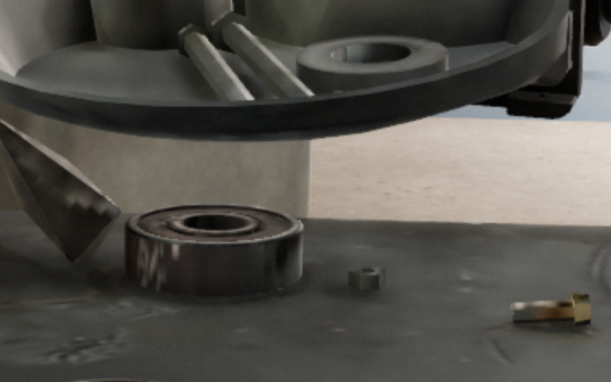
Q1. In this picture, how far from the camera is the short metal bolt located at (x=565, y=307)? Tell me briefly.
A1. Close to 0.390 m.

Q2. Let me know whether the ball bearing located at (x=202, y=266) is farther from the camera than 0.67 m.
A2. No

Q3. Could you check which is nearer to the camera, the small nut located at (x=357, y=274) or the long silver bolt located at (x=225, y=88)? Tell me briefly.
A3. The long silver bolt, I think.

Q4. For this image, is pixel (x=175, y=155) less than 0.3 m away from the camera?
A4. No

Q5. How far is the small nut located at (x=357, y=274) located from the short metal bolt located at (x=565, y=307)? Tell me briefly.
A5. Estimated: 0.057 m.

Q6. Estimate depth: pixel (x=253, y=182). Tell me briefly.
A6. 0.824 m from the camera.

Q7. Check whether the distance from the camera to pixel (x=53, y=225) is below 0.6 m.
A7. Yes

